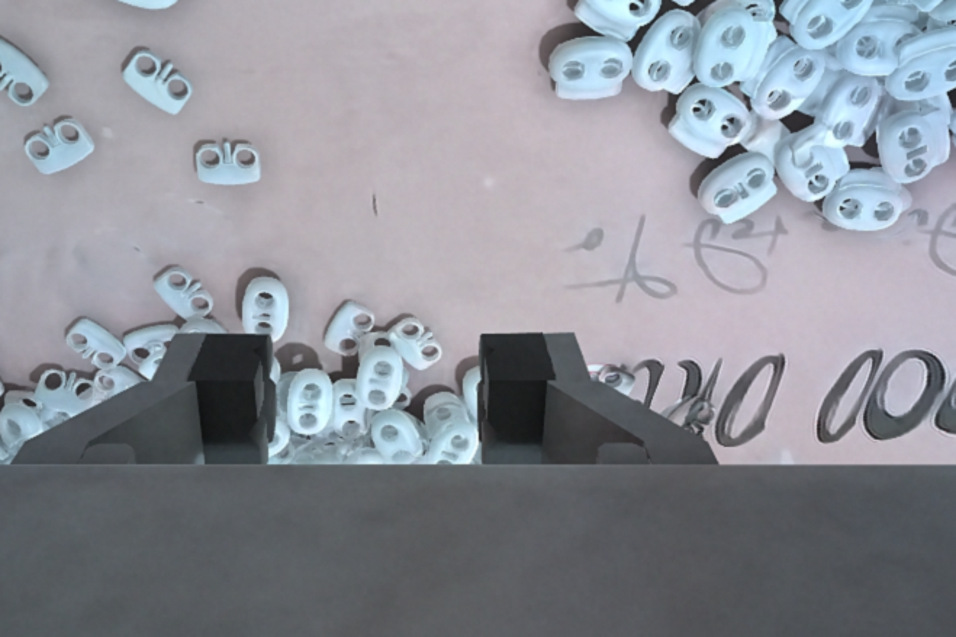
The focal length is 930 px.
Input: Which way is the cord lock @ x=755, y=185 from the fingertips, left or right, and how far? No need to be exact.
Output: right 4 inches
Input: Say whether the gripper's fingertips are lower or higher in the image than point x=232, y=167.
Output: lower
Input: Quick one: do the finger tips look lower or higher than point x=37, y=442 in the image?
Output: higher
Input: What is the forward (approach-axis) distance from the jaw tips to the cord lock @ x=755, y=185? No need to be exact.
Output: 5 inches
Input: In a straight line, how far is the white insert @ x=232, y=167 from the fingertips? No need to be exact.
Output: 5 inches
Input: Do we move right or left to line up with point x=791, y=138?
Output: right
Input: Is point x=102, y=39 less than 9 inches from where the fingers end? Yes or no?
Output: yes
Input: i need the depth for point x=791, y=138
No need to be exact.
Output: 10 inches
